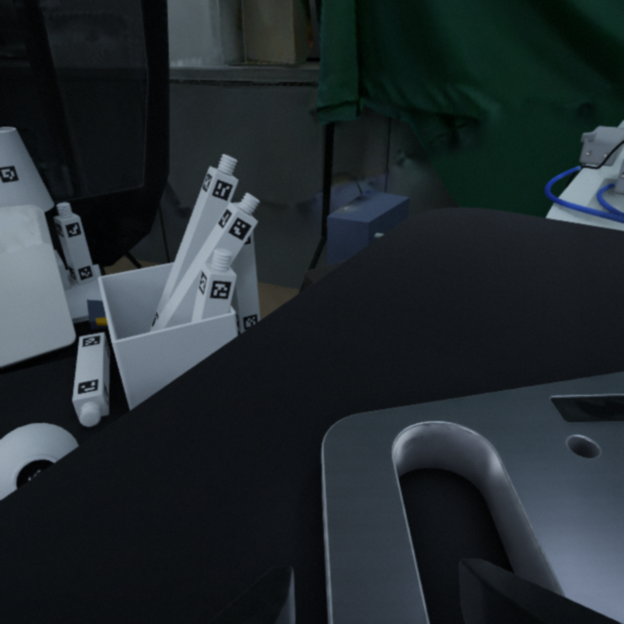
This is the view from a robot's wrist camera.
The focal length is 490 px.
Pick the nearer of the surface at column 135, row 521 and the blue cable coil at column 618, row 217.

the surface at column 135, row 521

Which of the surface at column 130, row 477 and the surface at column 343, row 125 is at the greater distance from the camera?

the surface at column 343, row 125

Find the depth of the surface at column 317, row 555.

about 5.2 in

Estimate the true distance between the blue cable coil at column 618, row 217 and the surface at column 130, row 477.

about 16.1 in

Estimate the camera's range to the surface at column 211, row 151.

about 67.7 in

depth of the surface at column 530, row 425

about 5.8 in

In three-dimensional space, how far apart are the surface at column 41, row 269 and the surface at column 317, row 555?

about 25.7 in

